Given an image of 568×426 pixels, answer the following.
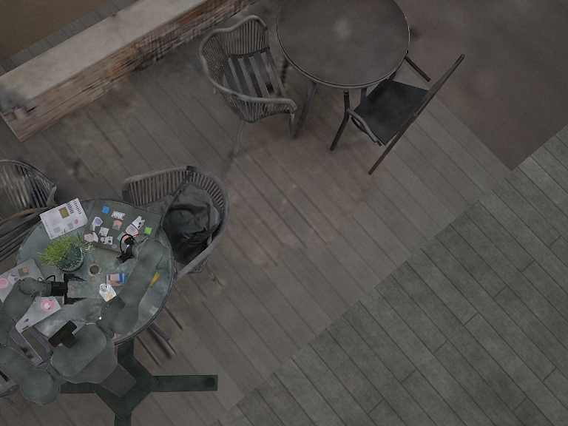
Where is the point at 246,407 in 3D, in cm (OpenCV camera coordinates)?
(-21.8, 113.7, 360.4)

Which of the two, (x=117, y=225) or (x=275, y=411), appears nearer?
(x=117, y=225)

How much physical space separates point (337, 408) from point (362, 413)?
152 mm

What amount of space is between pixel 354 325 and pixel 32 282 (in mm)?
1953

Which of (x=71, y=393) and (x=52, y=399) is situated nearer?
(x=52, y=399)

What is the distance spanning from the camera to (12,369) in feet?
7.80

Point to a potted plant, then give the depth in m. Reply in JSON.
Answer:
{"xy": [64, 260], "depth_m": 3.008}

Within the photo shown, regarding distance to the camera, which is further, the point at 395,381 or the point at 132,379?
the point at 395,381

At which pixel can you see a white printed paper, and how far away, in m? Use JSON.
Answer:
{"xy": [69, 220], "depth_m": 3.169}

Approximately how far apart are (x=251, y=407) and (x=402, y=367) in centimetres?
94.8

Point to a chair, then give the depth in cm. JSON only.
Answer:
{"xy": [7, 212], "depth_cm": 341.2}

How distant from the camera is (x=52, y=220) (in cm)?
316.1

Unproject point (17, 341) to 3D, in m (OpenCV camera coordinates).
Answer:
(-1.382, 0.665, 3.203)

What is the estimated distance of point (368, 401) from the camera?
12.090ft

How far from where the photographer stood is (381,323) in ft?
12.67

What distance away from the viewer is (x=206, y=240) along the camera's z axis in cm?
325.8

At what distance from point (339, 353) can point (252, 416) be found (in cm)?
63.7

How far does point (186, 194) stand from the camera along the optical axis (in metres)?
3.15

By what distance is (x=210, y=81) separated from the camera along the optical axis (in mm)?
3492

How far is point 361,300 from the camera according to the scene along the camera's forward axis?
153.58 inches
